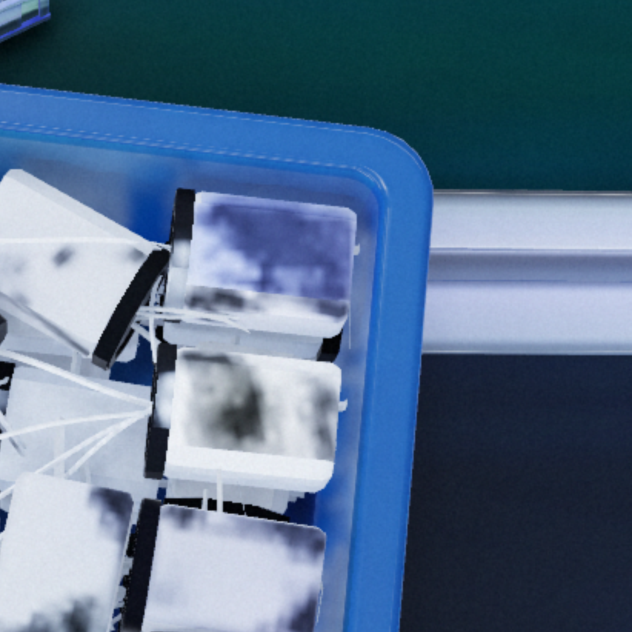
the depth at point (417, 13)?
approximately 0.679 metres

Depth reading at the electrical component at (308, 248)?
approximately 0.579 metres

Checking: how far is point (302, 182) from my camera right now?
approximately 0.585 metres

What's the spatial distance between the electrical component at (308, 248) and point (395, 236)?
approximately 0.021 metres

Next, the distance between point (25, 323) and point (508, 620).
approximately 0.145 metres

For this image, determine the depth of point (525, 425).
approximately 0.652 metres

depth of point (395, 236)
approximately 0.574 metres

